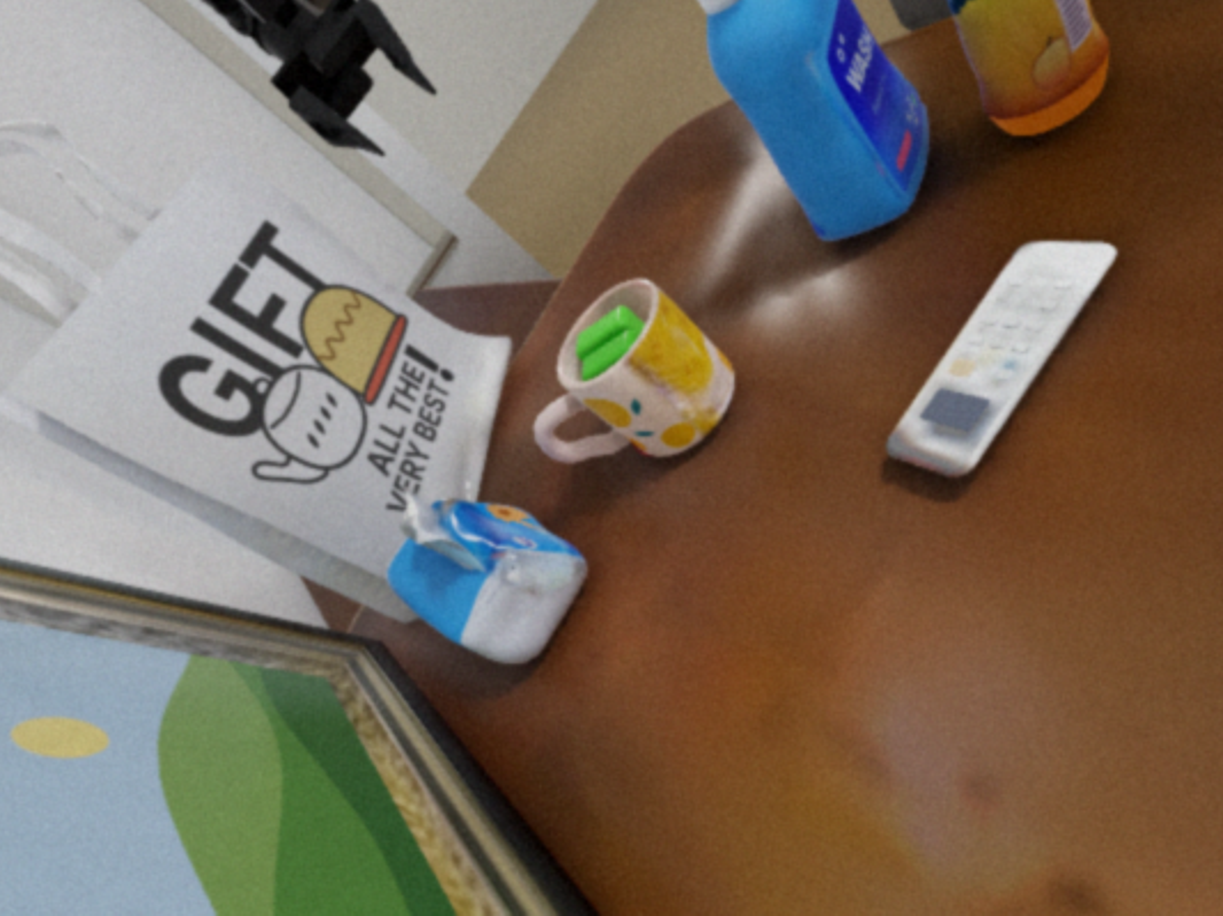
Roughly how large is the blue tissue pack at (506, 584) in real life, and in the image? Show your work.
Real span ≈ 12.8 cm
Edge pixels: (404, 533), (564, 613)
Apparent span = √((564 - 404)² + (613 - 533)²) = 179 px
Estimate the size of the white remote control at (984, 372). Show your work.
Real span ≈ 14.1 cm
Edge pixels: (922, 465), (1073, 243)
Apparent span = √((1073 - 922)² + (465 - 243)²) = 268 px
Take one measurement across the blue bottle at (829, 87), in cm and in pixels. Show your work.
Real span ≈ 10.0 cm
Edge pixels: (757, 133), (883, 53)
Apparent span = √((883 - 757)² + (133 - 53)²) = 149 px
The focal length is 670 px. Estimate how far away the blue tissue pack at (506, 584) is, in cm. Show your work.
Depth = focal length · real span / apparent span = 670 · 12.8 / 179 = 47.9 cm
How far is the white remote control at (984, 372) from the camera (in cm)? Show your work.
Depth = focal length · real span / apparent span = 670 · 14.1 / 268 = 35.2 cm
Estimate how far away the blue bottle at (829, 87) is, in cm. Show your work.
Depth = focal length · real span / apparent span = 670 · 10.0 / 149 = 45.0 cm
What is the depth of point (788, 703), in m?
0.34
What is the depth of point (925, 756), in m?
0.29
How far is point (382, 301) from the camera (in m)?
0.69
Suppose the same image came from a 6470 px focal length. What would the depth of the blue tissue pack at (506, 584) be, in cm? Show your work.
Depth = focal length · real span / apparent span = 6470 · 12.8 / 179 = 462.7 cm
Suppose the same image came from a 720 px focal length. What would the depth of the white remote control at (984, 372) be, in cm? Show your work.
Depth = focal length · real span / apparent span = 720 · 14.1 / 268 = 37.9 cm
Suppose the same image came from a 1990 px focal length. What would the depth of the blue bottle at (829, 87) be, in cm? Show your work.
Depth = focal length · real span / apparent span = 1990 · 10.0 / 149 = 133.6 cm
